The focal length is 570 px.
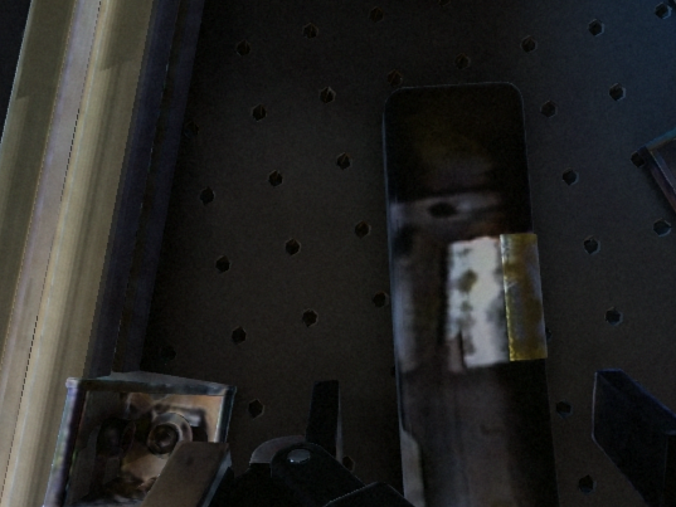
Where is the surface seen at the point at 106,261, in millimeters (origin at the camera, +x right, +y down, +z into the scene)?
(-66, 2, 163)

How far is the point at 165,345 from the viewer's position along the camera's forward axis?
0.645 ft

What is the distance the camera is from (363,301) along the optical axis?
195mm

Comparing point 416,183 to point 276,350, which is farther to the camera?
point 276,350

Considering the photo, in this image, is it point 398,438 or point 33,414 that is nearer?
point 33,414

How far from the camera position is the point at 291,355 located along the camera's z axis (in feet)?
0.636

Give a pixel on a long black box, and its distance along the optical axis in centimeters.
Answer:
[457,456], 15.8 centimeters

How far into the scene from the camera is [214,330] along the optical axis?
19.6 cm

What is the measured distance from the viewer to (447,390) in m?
0.161

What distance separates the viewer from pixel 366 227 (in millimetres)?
205

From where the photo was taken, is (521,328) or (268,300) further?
(268,300)

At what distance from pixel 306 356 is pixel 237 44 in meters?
0.117

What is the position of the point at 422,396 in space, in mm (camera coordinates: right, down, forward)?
(24, 41, 162)

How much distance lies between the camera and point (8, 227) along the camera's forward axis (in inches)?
6.48

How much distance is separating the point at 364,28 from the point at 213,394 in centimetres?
14.0

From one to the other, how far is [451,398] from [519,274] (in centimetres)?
4.1

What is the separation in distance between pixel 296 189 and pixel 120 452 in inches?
4.01

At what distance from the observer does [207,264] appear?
0.200 metres
